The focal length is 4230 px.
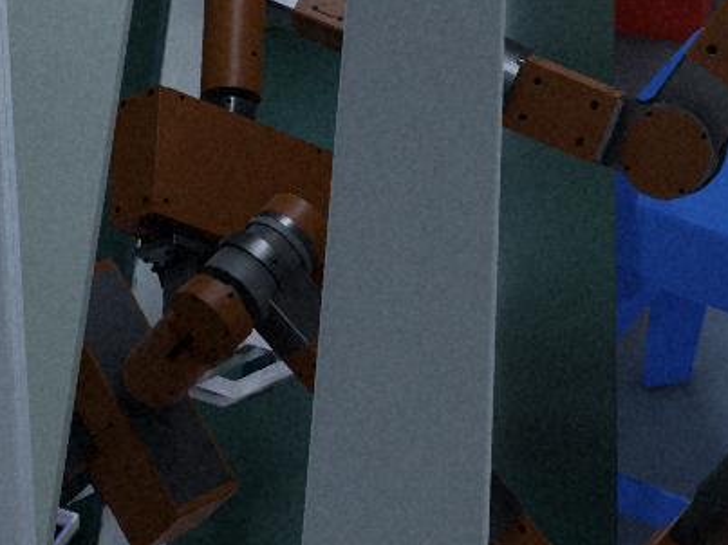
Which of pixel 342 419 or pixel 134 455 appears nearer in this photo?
pixel 342 419

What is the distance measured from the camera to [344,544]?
1.133 meters

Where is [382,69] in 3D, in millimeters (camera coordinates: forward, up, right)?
(1298, 62, 6)

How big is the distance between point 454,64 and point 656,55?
10.399 feet

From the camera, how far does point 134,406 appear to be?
2.470 m

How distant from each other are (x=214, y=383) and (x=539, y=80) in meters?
0.297

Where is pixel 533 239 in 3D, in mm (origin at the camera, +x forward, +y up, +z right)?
(3019, 24, 121)

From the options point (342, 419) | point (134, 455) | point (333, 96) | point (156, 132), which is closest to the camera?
point (342, 419)

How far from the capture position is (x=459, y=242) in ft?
4.045

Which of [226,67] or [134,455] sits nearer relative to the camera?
[134,455]

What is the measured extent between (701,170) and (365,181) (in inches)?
60.01

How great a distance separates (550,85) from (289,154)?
17.7 cm

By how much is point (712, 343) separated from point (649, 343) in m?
0.121

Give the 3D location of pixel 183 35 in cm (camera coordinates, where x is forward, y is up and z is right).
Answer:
(320.6, 18.0, -13.7)

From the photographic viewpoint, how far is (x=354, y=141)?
1.270 metres

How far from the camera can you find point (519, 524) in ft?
7.869

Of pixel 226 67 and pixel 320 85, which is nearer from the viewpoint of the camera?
pixel 226 67

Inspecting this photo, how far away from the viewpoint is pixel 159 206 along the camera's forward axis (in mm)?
2640

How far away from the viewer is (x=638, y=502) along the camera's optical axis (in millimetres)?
3678

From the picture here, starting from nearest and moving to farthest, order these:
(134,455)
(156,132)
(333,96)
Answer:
(134,455) < (156,132) < (333,96)

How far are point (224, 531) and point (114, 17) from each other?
1.591 ft

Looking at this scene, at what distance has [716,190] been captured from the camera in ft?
11.587

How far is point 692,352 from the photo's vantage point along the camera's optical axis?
4016 mm
